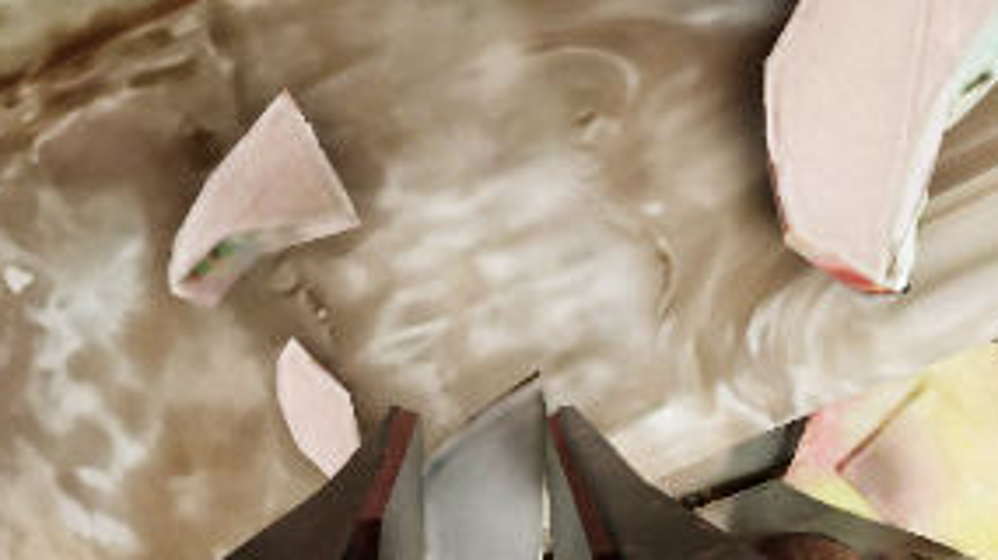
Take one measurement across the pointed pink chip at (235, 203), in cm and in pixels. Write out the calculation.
Physical span: about 3.1 cm
Opposite edges: (175, 238), (325, 154)
Span in the image = sqrt((325 - 175)^2 + (238 - 154)^2) = 172 px
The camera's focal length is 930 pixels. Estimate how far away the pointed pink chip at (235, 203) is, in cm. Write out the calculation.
Distance = focal length * physical span / span in the image = 930 * 3.1 / 172 = 16.8 cm
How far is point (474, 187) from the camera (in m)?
0.178
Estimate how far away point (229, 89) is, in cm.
18.1
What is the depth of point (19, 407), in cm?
18.9
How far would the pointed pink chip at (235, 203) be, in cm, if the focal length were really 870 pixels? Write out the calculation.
Distance = focal length * physical span / span in the image = 870 * 3.1 / 172 = 15.7 cm
